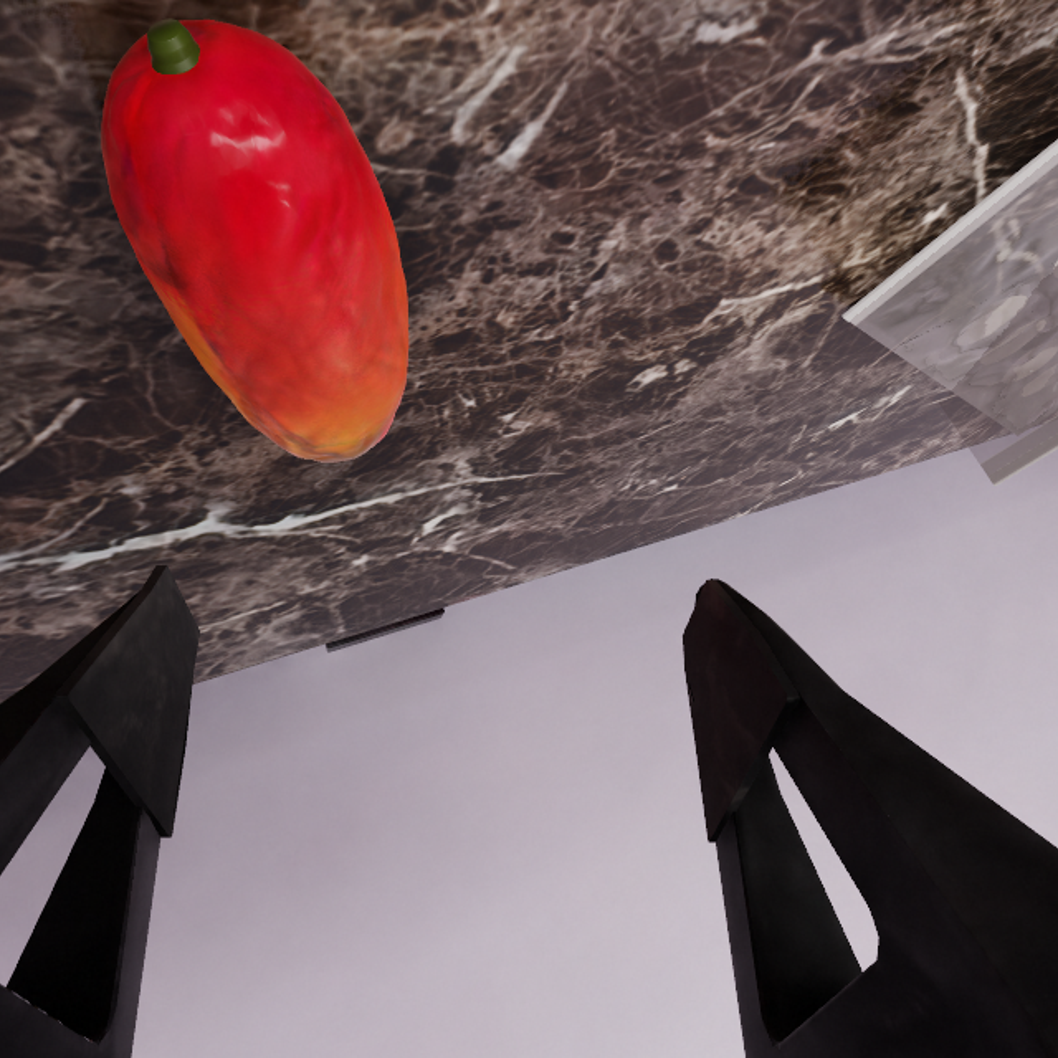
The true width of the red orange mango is 0.045 m.
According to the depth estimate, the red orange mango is 0.123 m from the camera.
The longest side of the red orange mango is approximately 0.096 m.
